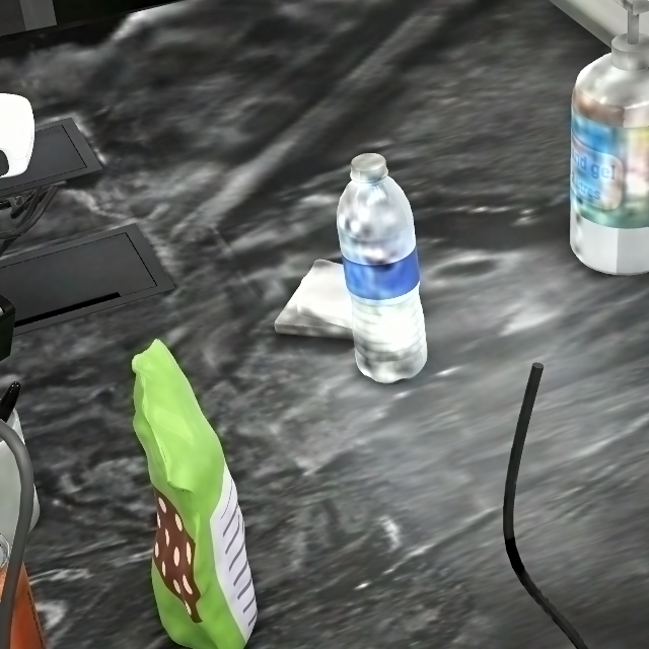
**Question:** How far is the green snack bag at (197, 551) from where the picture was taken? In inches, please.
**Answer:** 44.3 in

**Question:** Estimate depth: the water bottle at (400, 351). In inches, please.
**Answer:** 56.4 in

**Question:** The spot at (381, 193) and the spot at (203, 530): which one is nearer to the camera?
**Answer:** the spot at (203, 530)

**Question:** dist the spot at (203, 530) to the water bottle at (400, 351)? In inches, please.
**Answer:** 14.0 in

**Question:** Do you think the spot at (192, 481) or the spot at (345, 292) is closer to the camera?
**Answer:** the spot at (192, 481)

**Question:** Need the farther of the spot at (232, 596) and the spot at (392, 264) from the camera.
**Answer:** the spot at (392, 264)

